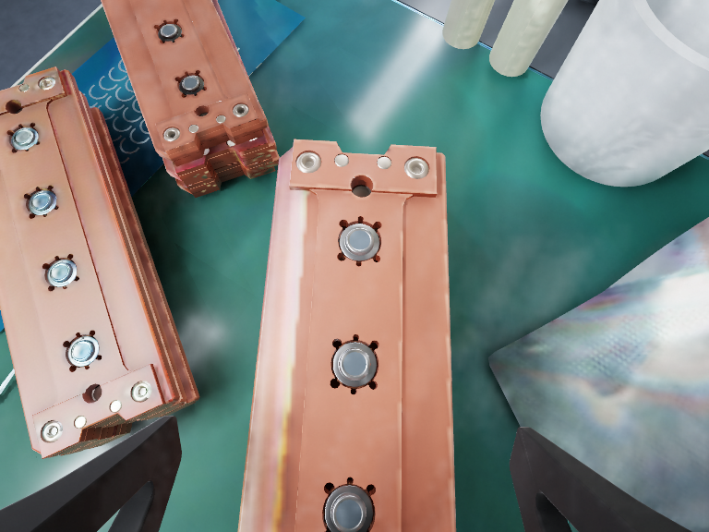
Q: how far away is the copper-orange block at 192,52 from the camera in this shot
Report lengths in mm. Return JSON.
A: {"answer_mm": 232}
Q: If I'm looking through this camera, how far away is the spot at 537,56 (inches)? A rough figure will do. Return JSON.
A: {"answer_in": 12}
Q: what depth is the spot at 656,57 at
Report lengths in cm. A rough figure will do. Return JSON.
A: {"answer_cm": 18}
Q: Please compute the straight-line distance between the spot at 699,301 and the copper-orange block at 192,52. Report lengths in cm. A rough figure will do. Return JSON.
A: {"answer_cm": 30}
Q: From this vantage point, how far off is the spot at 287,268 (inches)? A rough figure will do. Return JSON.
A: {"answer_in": 5}
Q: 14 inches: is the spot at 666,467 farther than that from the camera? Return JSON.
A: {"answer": false}
